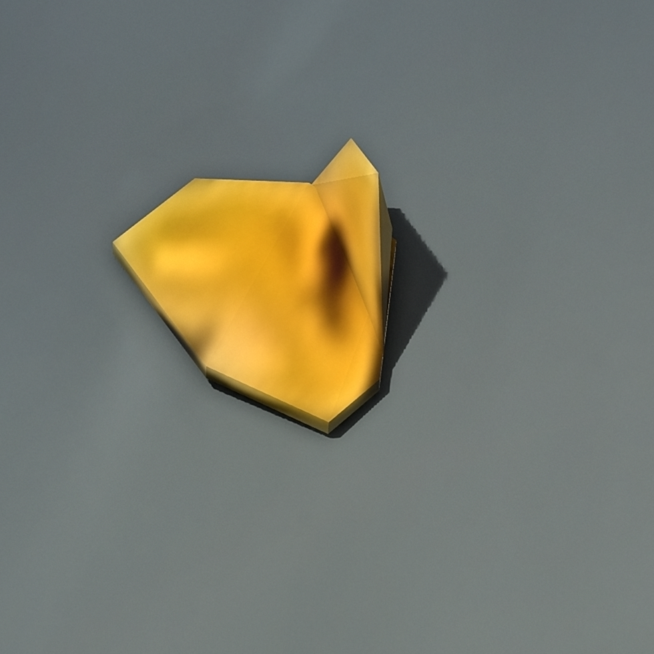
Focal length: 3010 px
Which is farther out, point (462, 25) or point (381, 606)?

point (462, 25)

How far back from the lens is the small yellow scrap at (255, 283)?

52.9 centimetres

How far off is point (97, 638) from whoever took this picture?

48.6 centimetres

